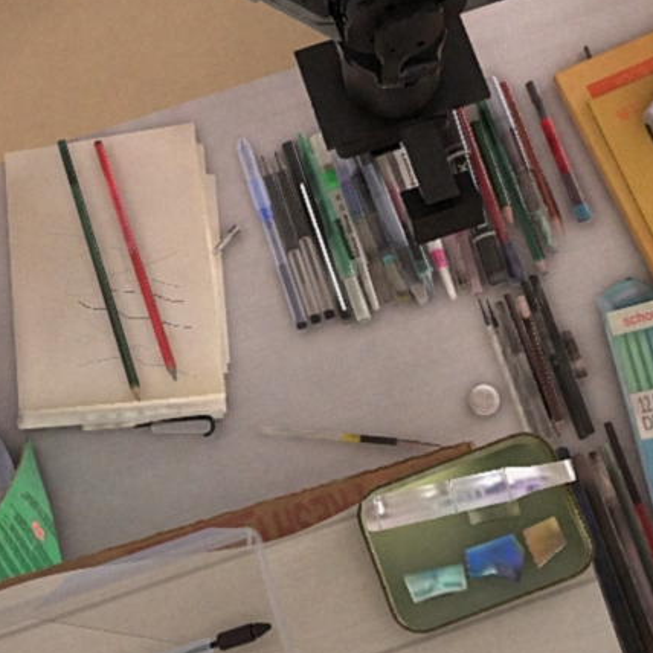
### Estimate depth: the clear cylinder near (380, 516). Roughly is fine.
Maybe 51 cm.

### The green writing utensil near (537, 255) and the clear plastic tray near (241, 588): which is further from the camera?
The green writing utensil, by depth.

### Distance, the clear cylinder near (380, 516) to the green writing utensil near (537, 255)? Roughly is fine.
It's about 28 cm.

